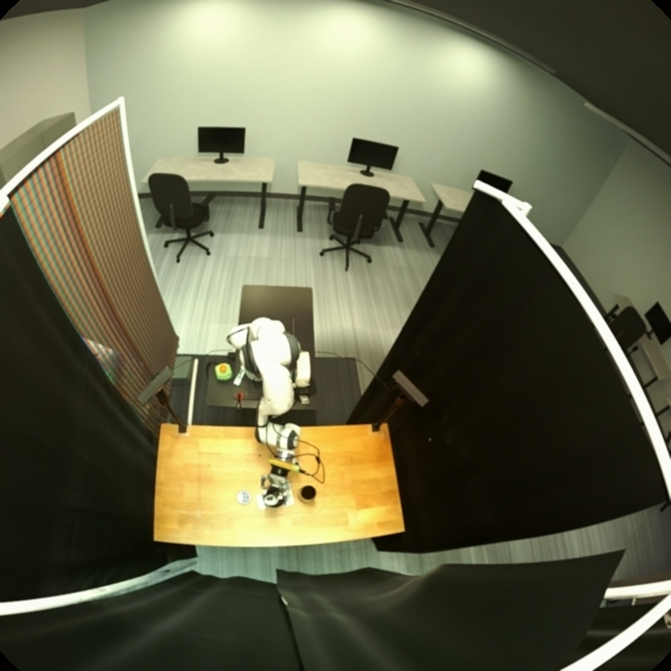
Check whether pixel (48, 339) lies at a greater depth than pixel (12, 239).
Answer:
Yes
How far off is pixel (308, 299) from whoever took this picture?
Answer:
2117 mm
Can you tell how far pixel (523, 608) is from the camera?
Answer:
340 mm
I'm trying to figure out if pixel (431, 396) or pixel (321, 333) is closer to the camera. Which?
Answer:
Pixel (431, 396)
Range to pixel (531, 632)?
Answer:
272 mm
how far away is pixel (431, 396) from pixel (48, 339)
Answer:
1446 mm
Tell me how far it is between pixel (12, 239) and pixel (523, 608).
Answer:
1403 mm
